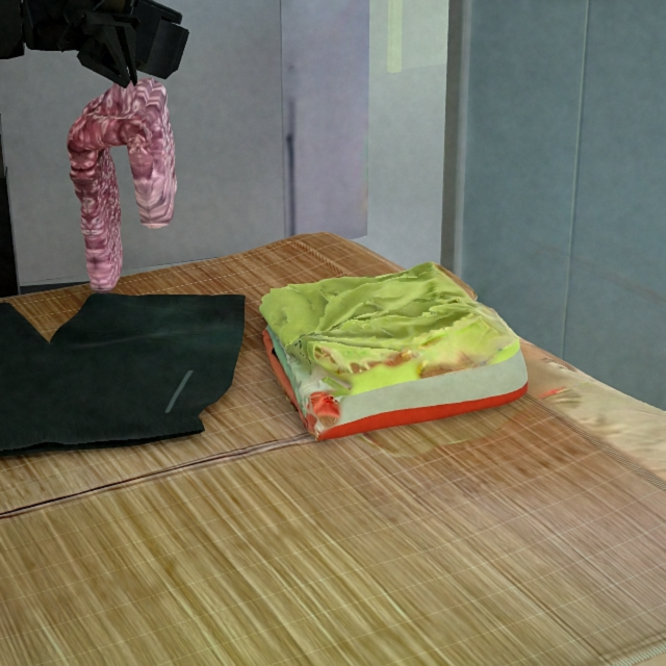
What depth does the camera see the folded clothes seen at (451, 386) at?
1.81m.
What depth does the camera see the pink patterned garment seen at (144, 136) at?
1.70m.
What depth does the camera see pixel (595, 479) at?
1.66m.
